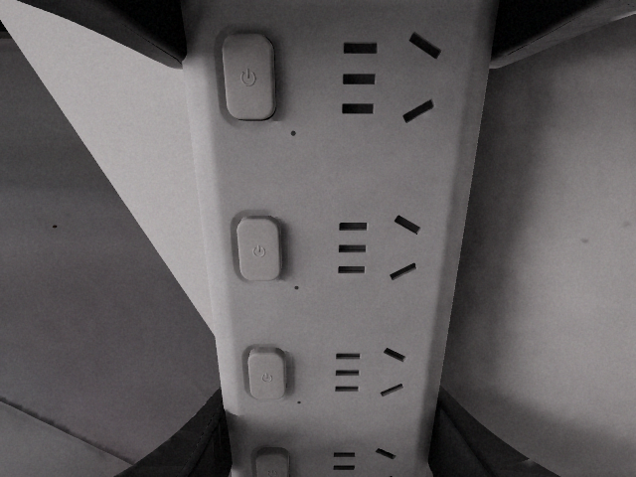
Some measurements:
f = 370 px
Distance from the spot at pixel (120, 317) to the spot at pixel (418, 2) in millimetres? Reply in plain English. The segment joining the spot at pixel (418, 2) and the spot at pixel (120, 317) has a length of 799 millimeters.
Distance from the spot at pixel (630, 347) to the spot at pixel (397, 199) in millimetres? Reply in plain English. The segment joining the spot at pixel (397, 199) and the spot at pixel (630, 347) has a length of 84 millimeters.
Distance from the spot at pixel (454, 276) to the spot at pixel (263, 129) in millimetres? Reply in plain English. The segment joining the spot at pixel (263, 129) and the spot at pixel (454, 276) has a length of 66 millimeters.
How far back from the lens is the spot at pixel (418, 2) in millimetres? Reply in plain English. The camera sees the spot at pixel (418, 2) at a depth of 78 millimeters.
